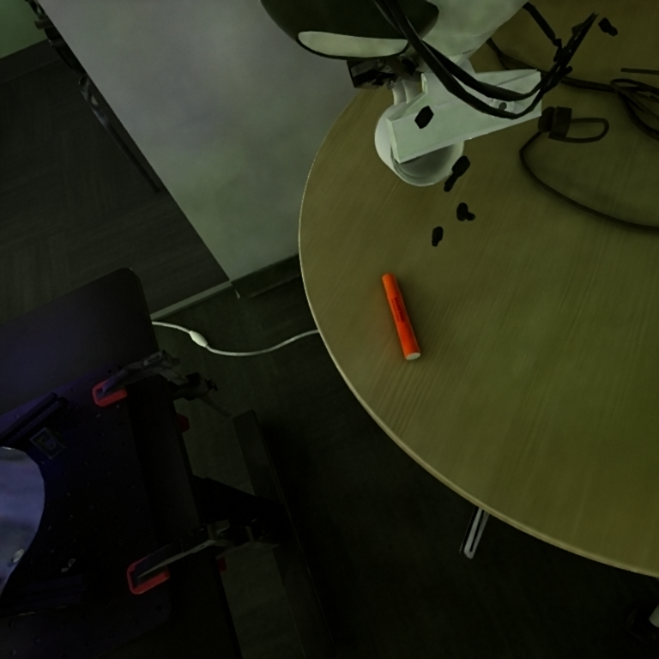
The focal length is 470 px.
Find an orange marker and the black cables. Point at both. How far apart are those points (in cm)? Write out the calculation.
Orange marker: pixel (408, 353), depth: about 53.9 cm
Black cables: pixel (621, 99), depth: about 65.2 cm
Gap in the image plane: about 47.2 cm
Depth gap = 65.2 - 53.9 = 11.3 cm
Straight-line distance = sqrt(gap in the image plane^2 + depth gap^2) = sqrt(47.2^2 + 11.3^2) = 48.5 cm
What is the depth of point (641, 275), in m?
0.548
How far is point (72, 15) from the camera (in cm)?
76.3
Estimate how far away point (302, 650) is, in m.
1.073
